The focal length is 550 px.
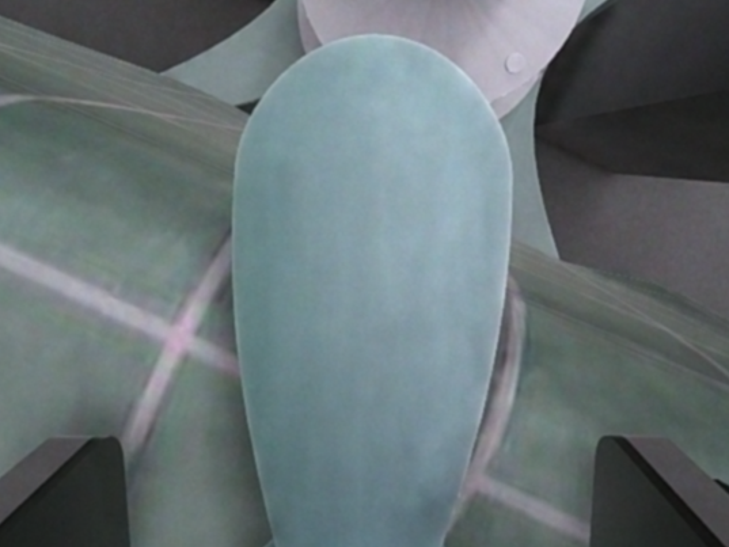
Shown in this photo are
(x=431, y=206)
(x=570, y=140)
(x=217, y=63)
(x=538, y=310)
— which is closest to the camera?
(x=431, y=206)

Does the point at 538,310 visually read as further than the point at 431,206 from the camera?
Yes

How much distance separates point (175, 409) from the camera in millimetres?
82

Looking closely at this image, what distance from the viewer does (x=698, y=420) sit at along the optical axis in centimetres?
9.2

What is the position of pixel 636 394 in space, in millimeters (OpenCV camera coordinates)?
(45, 20, 91)

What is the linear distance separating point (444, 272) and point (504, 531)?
0.182 feet

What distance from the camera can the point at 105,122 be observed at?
102 millimetres

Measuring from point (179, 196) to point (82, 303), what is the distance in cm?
2.2

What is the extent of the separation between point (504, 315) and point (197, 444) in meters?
0.054

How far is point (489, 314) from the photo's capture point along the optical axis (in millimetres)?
53

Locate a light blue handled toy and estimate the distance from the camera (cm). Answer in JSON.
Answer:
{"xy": [369, 175], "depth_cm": 4.5}

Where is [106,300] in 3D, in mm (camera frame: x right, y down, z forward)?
(-37, 4, 80)

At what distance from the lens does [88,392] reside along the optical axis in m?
0.082

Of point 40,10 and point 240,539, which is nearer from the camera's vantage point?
point 240,539

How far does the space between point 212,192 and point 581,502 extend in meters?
0.077

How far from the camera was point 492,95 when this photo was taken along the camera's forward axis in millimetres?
441

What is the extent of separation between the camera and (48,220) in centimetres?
8.1

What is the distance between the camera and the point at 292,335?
0.050 metres
